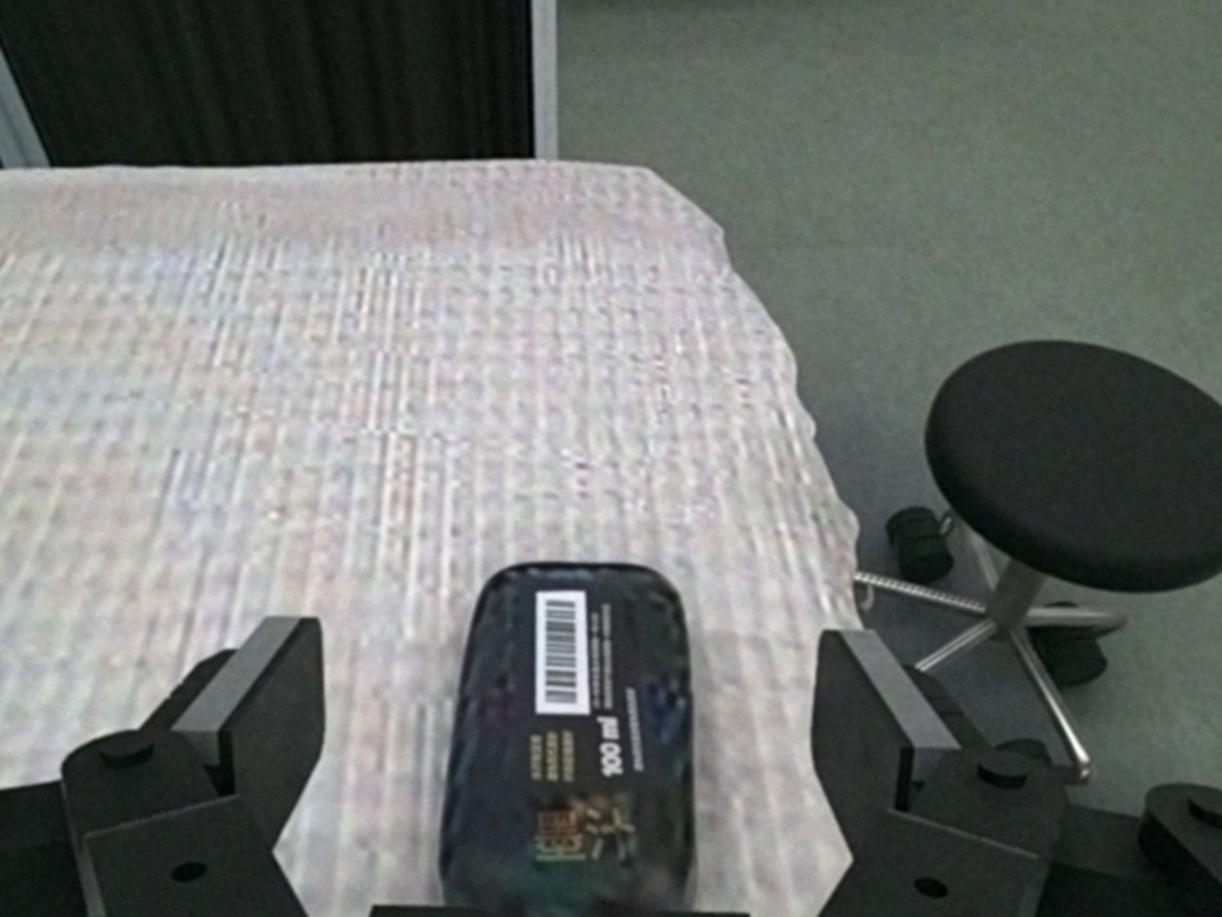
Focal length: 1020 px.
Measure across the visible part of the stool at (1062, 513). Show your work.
True size ~ 30.4 cm
Opposite edges: (972, 646), (1163, 366)
Apparent size = sqrt((1163 - 972)**2 + (646 - 366)**2) = 339 px
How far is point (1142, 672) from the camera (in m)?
1.070
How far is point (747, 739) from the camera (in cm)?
22.4
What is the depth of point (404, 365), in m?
0.307
